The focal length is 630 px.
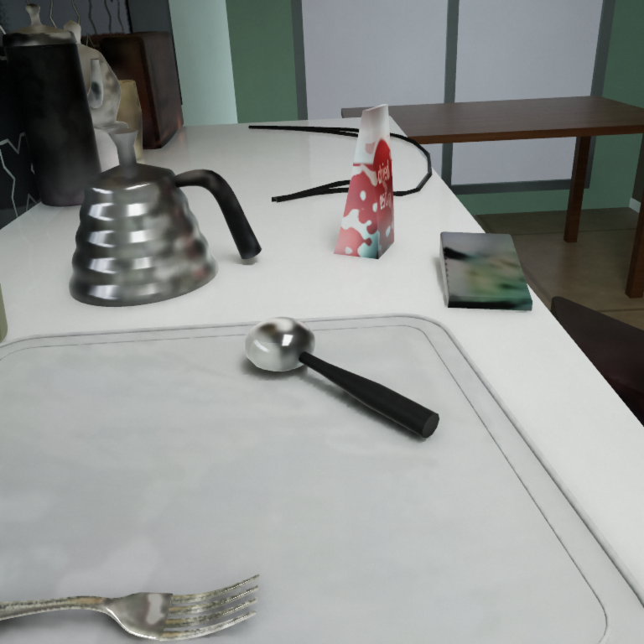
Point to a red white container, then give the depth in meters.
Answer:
(376, 225), 0.688 meters

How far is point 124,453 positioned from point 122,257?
0.873 feet

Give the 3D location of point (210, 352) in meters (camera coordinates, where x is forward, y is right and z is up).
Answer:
(0.520, -0.091, -0.025)

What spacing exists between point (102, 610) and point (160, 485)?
0.098 m

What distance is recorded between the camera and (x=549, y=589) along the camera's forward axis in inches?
11.59

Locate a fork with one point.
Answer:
(141, 614)

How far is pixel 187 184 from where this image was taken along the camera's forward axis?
0.648 m

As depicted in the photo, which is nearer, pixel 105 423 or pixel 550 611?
pixel 550 611

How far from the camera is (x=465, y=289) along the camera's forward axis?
583mm

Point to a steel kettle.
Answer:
[122, 265]

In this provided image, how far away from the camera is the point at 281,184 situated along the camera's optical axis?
1.042 m

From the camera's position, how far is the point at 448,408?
431 mm

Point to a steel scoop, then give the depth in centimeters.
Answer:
[273,351], 46.2 centimeters

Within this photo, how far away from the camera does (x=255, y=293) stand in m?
0.634

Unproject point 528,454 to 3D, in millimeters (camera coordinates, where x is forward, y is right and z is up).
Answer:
(383, 126, -80)

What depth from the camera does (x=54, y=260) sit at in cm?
75.3

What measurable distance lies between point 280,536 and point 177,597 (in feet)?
0.199

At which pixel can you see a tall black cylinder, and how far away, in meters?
(60, 103), 0.915 meters

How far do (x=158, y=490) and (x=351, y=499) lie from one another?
114 millimetres

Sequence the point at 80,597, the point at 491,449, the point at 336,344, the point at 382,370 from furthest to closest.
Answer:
the point at 336,344 > the point at 382,370 > the point at 491,449 > the point at 80,597

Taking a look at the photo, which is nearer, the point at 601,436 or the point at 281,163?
the point at 601,436

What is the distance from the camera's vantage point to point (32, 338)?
1.827ft

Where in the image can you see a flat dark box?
(472, 262)
